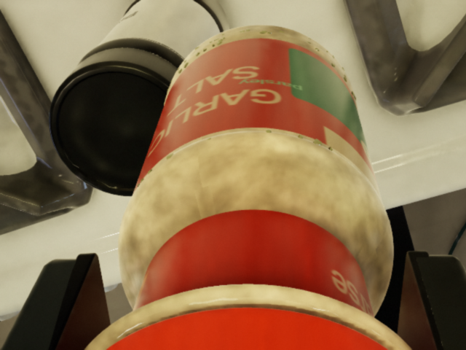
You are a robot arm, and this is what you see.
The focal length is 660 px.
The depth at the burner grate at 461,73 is 28.6 cm.
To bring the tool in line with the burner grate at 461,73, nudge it right.
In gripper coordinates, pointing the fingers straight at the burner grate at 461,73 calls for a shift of 8.3 cm to the right and 3.9 cm down.
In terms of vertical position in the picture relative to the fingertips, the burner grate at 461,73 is further up.
